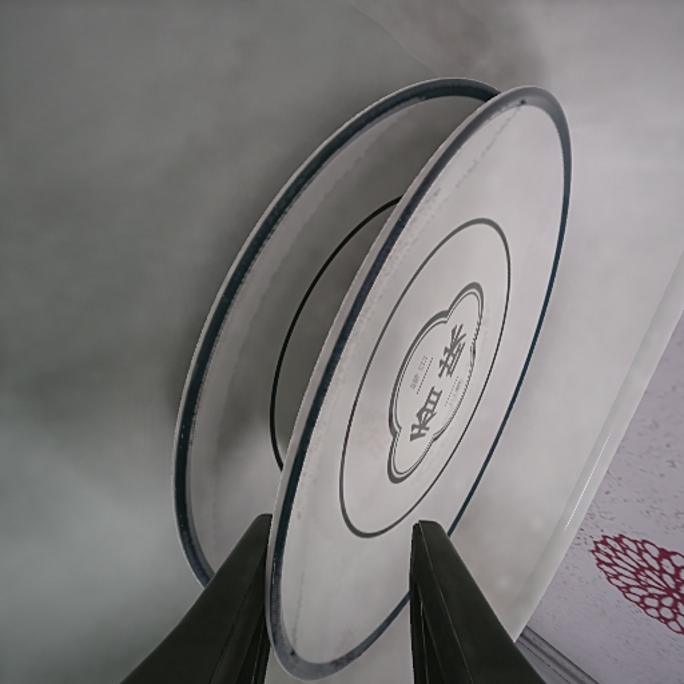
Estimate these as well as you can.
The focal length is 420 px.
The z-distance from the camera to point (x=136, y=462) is 10.0cm.
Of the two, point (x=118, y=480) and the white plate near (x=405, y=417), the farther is the white plate near (x=405, y=417).
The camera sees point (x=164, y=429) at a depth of 10.2cm.
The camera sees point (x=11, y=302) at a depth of 7.1cm.
